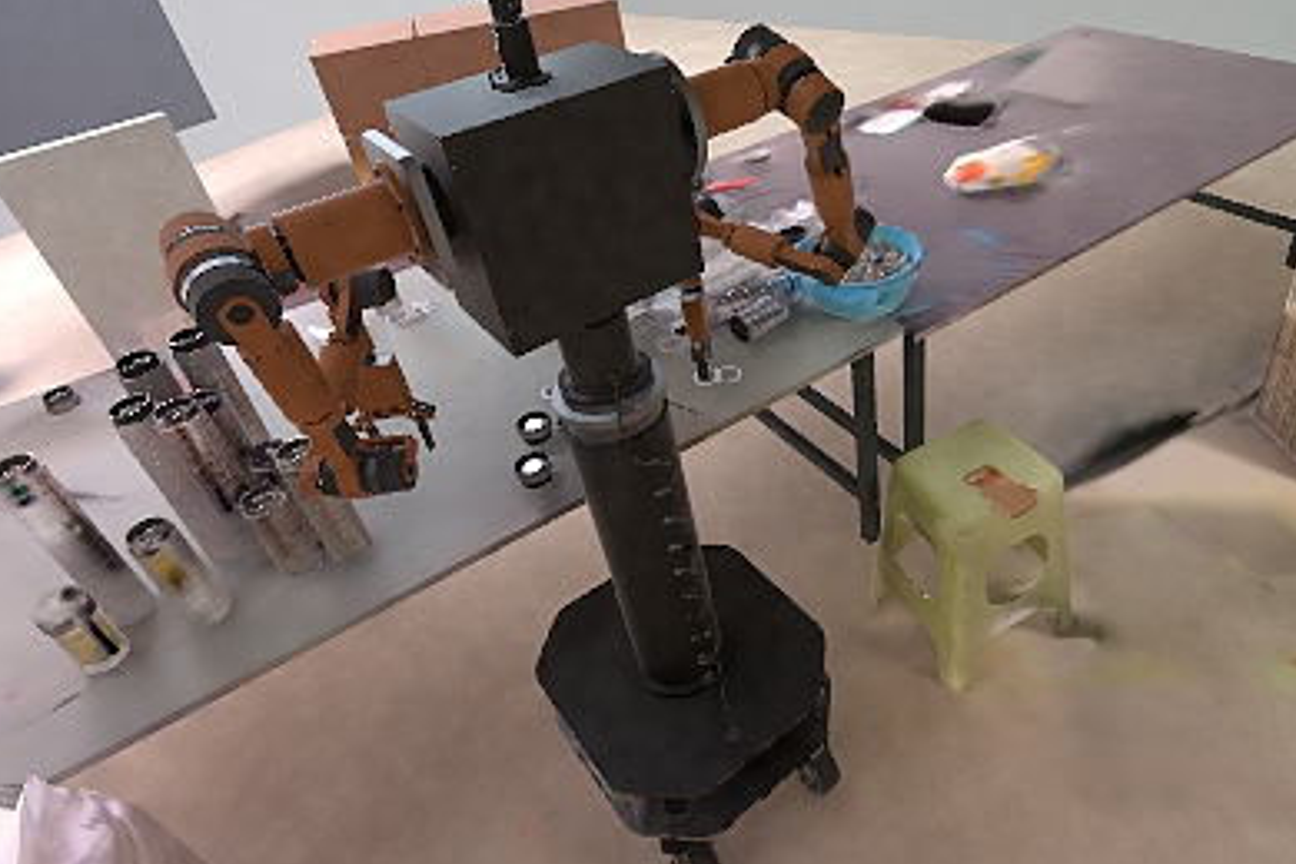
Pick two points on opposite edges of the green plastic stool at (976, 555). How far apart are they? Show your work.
True span: about 44.1 cm
Opposite edges: (914, 451), (1016, 622)
Span in pixels = sqrt((1016 - 914)^2 + (622 - 451)^2) = 199 px
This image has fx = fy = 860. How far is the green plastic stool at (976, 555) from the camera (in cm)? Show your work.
Distance = focal length * true span / span in pixels = 860 * 44.1 / 199 = 190.6 cm
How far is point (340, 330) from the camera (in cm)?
124.5
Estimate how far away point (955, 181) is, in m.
2.417
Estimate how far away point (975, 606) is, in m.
1.808
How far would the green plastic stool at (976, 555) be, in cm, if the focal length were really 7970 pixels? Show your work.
Distance = focal length * true span / span in pixels = 7970 * 44.1 / 199 = 1766.2 cm
